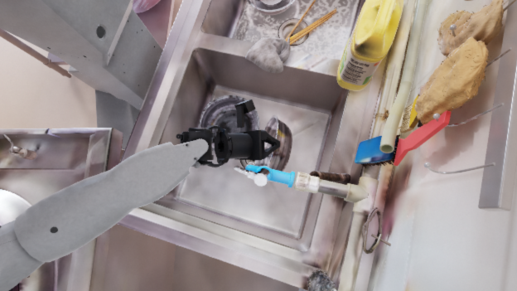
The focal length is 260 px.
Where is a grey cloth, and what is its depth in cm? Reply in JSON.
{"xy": [266, 49], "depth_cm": 69.6}
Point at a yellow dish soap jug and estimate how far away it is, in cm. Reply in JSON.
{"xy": [380, 36], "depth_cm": 46.7}
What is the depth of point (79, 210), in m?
0.43
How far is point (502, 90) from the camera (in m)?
0.25
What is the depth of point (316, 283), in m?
0.52
